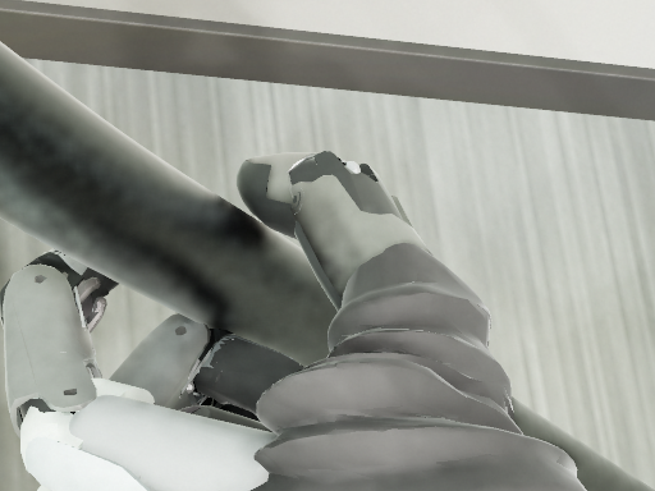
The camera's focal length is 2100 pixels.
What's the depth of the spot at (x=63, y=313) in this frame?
That's 14.2 in.

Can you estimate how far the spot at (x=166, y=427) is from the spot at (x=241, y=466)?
I'd say 0.6 in.

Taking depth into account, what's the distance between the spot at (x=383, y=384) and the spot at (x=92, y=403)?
Approximately 2.0 in.

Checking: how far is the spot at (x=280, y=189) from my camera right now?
Estimated at 14.4 in.

